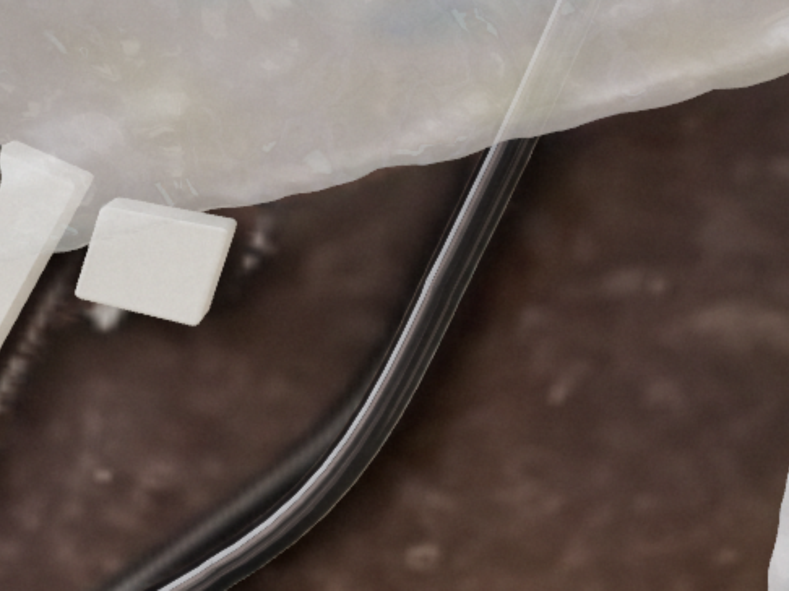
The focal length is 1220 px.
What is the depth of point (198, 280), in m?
0.18
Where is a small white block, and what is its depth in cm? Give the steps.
Position in the image: (182, 260)
Opposite edges: (93, 243), (220, 274)
Size in the image = √((220 − 93)² + (274 − 243)²) = 131 px
Real size ≈ 1.8 cm
Distance from the camera = focal length × real size / size in the image = 1220 × 1.8 / 131 = 16.8 cm
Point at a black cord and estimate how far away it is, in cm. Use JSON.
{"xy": [297, 512], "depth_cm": 18.5}
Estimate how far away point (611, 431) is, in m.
0.19
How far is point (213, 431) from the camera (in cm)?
18.9
